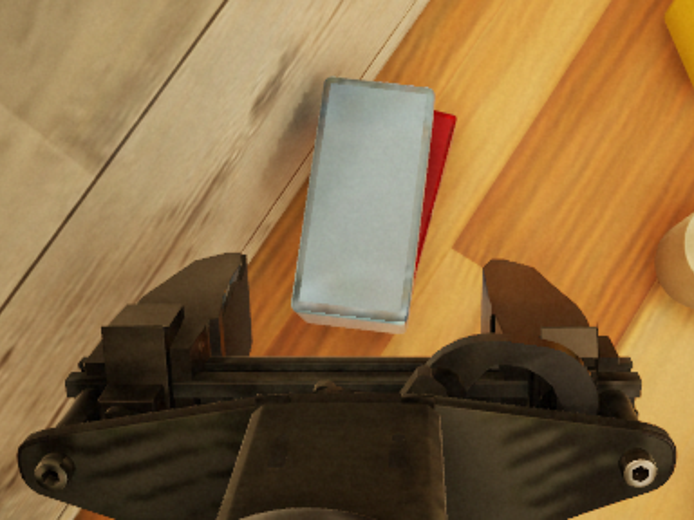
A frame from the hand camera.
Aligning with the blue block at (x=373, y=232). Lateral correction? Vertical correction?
right: 1 mm, then up: 9 mm
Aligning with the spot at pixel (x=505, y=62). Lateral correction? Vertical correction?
right: 40 mm, then up: 39 mm
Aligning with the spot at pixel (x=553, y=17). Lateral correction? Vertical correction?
right: 56 mm, then up: 52 mm
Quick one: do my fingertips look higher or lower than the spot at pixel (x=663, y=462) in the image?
higher
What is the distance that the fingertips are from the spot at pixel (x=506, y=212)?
87 mm
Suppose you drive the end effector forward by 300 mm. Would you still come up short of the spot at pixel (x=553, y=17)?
no
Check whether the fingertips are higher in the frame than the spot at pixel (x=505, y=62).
no
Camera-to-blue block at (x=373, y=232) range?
211 mm
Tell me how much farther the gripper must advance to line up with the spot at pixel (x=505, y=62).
102 mm
